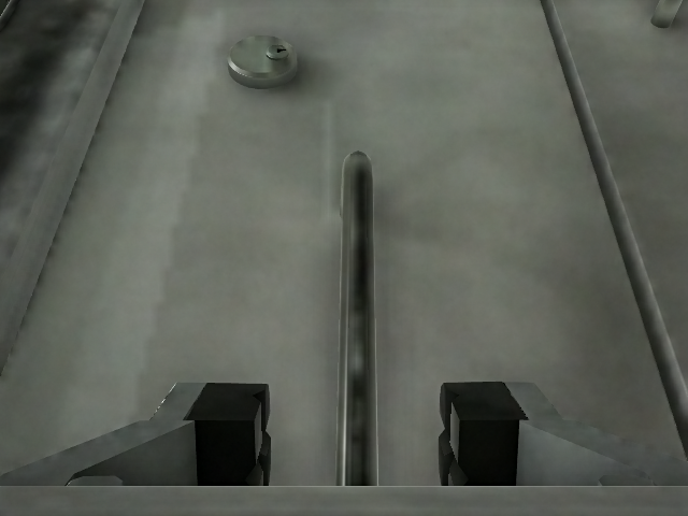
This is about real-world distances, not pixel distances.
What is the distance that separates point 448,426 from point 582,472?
0.95 inches

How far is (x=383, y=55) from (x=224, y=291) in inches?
4.63

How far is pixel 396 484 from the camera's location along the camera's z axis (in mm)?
140

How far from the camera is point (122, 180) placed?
0.192 meters

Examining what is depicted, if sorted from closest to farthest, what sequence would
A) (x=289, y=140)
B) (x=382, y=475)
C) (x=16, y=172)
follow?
(x=382, y=475) → (x=16, y=172) → (x=289, y=140)

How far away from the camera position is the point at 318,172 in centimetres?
19.8

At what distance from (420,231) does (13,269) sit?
0.358ft

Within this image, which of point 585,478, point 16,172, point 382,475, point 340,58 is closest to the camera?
point 585,478

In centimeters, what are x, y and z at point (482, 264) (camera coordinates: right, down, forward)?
(3.9, 0.2, 17.8)

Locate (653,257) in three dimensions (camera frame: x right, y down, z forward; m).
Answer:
(0.087, 0.000, 0.179)

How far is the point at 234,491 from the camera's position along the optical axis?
5.3 cm

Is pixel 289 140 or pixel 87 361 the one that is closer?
pixel 87 361

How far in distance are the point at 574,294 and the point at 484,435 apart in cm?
9.7

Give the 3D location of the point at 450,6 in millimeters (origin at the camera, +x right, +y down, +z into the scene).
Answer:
(43, -102, 259)

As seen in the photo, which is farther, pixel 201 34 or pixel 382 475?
pixel 201 34

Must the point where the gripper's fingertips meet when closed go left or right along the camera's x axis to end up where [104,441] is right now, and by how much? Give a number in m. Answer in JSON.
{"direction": "left", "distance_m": 0.032}

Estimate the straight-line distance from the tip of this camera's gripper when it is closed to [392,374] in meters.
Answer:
0.050

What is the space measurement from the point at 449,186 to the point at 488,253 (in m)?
0.027

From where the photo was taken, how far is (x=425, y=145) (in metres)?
0.207

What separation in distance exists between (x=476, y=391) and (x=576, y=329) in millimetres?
80

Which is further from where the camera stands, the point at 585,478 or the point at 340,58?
the point at 340,58

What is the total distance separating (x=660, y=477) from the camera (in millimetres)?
69

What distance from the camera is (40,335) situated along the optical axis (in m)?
0.159

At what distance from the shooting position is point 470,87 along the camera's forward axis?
0.744 ft

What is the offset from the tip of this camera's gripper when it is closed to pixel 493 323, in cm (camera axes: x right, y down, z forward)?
(3.7, -1.1, 5.9)

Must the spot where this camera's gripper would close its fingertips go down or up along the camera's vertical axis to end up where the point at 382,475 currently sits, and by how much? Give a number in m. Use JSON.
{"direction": "down", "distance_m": 0.021}

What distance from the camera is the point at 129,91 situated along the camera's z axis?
0.715ft
